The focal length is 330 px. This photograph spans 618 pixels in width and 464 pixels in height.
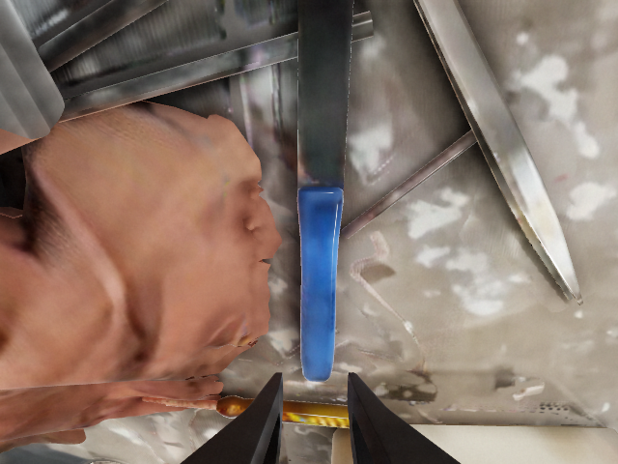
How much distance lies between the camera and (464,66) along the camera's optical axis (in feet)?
0.316

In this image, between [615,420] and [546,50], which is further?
[615,420]

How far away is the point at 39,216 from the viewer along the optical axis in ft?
0.366

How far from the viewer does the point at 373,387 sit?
17.5 cm

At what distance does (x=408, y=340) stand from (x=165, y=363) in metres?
0.108

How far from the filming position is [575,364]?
158 millimetres

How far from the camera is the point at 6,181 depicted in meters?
0.134

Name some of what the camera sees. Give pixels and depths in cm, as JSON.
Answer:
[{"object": "blue handled knife", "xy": [326, 139], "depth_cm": 11.0}, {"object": "reddish-brown cloth", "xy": [149, 209], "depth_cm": 11.0}, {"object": "grey metal bar", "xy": [230, 65], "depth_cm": 10.2}, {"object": "steel tweezers", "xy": [513, 169], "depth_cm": 10.9}]

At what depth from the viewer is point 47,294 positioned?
0.105 m

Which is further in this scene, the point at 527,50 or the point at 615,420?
the point at 615,420

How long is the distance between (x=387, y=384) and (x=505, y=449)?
0.065 meters

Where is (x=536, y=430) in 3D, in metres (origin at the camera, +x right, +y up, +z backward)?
(0.118, -0.103, -0.174)

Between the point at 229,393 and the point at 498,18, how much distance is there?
7.97 inches

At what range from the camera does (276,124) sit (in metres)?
0.116

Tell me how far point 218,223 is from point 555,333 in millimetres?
155

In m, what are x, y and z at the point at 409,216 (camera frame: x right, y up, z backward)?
(0.039, 0.006, -0.129)

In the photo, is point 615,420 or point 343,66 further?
point 615,420

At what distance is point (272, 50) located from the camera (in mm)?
100
